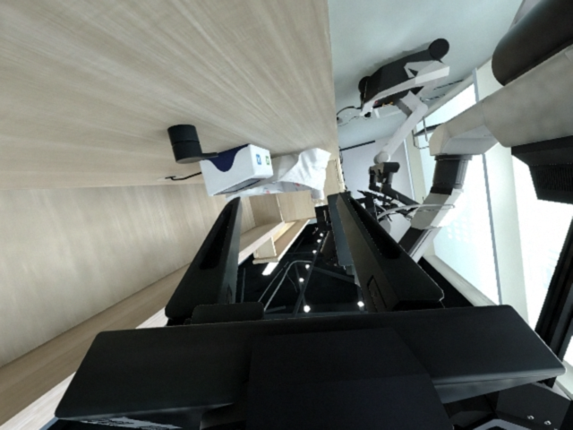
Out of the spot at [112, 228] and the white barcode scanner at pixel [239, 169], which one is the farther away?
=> spot at [112, 228]
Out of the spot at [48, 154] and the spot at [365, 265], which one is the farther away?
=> spot at [48, 154]
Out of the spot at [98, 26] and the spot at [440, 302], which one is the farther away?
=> spot at [98, 26]
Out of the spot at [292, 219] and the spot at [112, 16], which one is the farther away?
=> spot at [292, 219]
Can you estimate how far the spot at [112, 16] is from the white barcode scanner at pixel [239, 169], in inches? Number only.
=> 10.7
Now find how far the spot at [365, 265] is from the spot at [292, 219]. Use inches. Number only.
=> 38.8
